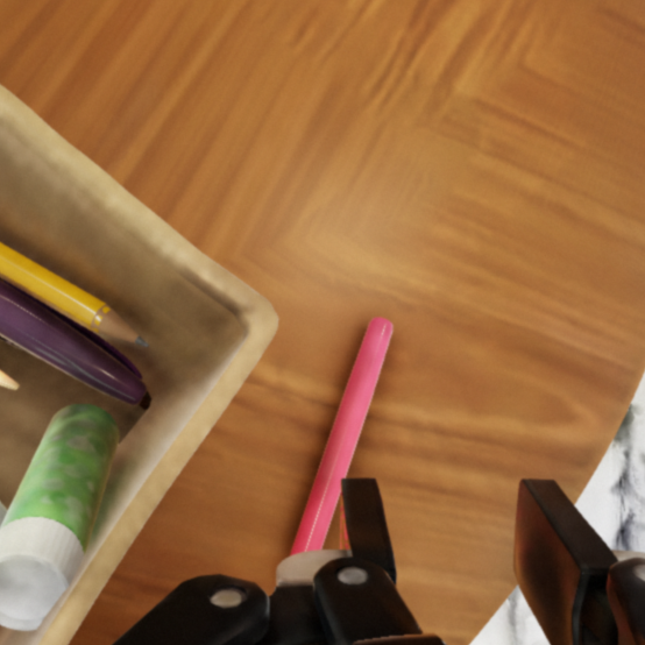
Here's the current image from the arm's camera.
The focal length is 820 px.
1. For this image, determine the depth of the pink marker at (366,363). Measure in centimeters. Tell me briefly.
The range from the camera to the pink marker at (366,363) is 28.4 cm.
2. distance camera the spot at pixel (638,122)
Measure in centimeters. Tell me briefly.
The camera sees the spot at pixel (638,122) at a depth of 38.2 cm.
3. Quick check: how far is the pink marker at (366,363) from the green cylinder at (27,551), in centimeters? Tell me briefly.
Straight-line distance, the pink marker at (366,363) to the green cylinder at (27,551): 15.1 cm.
